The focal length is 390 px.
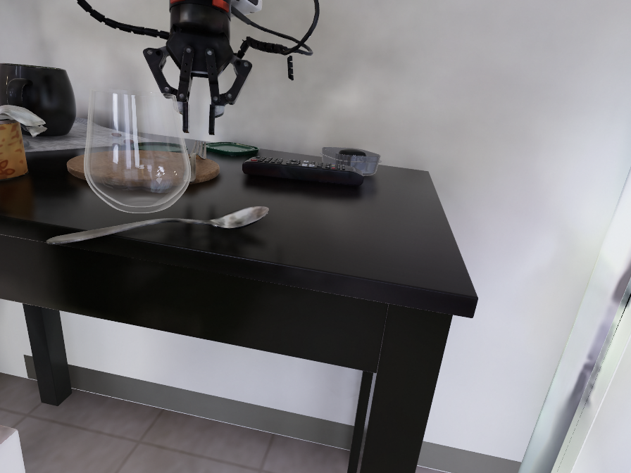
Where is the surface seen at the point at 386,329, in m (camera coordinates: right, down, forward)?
(0.058, 0.076, 0.318)

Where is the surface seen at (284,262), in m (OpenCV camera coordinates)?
(-0.023, 0.020, 0.306)

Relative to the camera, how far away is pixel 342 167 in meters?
0.56

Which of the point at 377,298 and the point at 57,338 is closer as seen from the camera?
the point at 377,298

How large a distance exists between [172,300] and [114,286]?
0.06 metres

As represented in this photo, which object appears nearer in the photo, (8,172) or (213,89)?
(8,172)

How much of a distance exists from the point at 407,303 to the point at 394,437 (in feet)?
0.47

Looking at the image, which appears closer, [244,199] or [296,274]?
[296,274]

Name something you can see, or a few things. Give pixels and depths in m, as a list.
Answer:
- can (3,154): 0.425 m
- dark green rectangular lid (238,148): 0.743 m
- silver spoon (237,221): 0.370 m
- black remote control (277,169): 0.556 m
- clear stemless glass (132,136): 0.332 m

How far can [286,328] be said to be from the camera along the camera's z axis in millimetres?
338

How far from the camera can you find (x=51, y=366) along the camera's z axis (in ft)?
3.39

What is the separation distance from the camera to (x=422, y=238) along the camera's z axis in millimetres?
385

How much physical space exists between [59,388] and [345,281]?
110.7cm

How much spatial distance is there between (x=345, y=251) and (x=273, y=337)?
0.319 feet

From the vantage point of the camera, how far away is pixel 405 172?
0.71 metres

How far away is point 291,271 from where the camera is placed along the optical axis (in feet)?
0.99

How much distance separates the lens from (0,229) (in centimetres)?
34.6

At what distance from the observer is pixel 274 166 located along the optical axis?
1.820 feet
